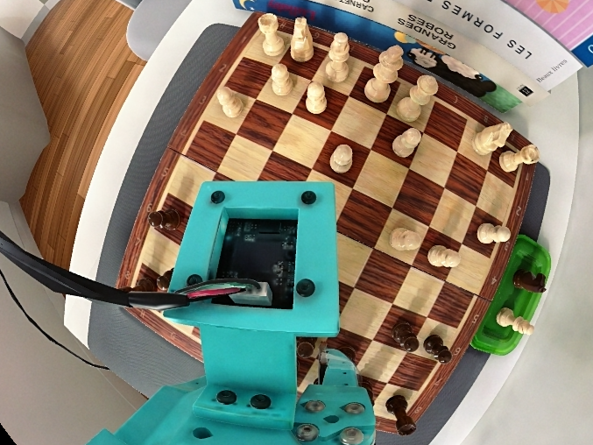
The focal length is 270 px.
Q1. Is the robot's tool lined up with the white pawn at [400, 243], allowing 4.9 centimeters of error? Format: JSON
A1. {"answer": false}

Q2. How far does the TCP still need to travel forward to reach the level of the thin book at [445, 40], in centimeters? Format: JSON
A2. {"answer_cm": 2.3}

Q3. Distance from the jaw tips to the white pawn at [400, 243] along the approach axis, in centimeters? Format: JSON
A3. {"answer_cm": 2.4}

Q4. fingertip offset to the white bishop at [339, 74] in gripper frame, in centimeters? Format: JSON Positive means left and up and forward.
A4. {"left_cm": -2.0, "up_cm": 17.3, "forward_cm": 3.3}

Q5. What forward distance along the tool axis separates the fingertips from the white rook at [532, 151], in centimeters? Format: JSON
A5. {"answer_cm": 1.0}

Q6. What distance lies between the black pawn at [430, 347] and the tips of the gripper, in centimeters? Format: JSON
A6. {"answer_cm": 9.4}

Q7. If the end effector travels 10 centimeters straight along where it's pointed, does it stop short of the book at [367, 32]? Format: JSON
A7. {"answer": false}

